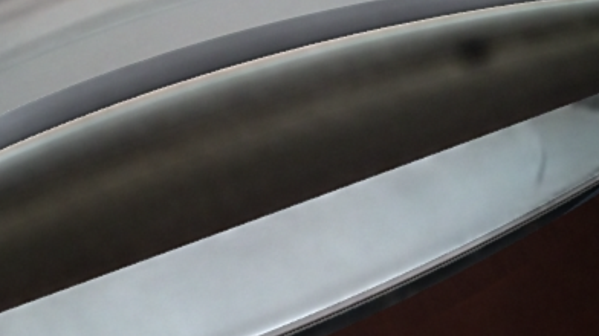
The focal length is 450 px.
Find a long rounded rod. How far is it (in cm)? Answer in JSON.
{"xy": [272, 127], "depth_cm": 8.5}
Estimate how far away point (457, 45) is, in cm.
10.0
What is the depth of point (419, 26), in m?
0.103
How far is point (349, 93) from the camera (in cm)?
9.0
